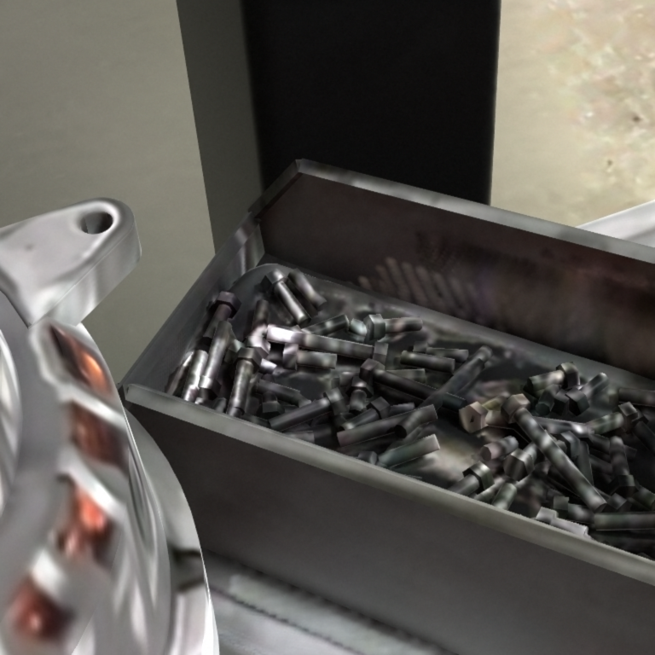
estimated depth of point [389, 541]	12.5 inches
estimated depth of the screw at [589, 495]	13.1 inches
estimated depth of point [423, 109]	30.6 inches
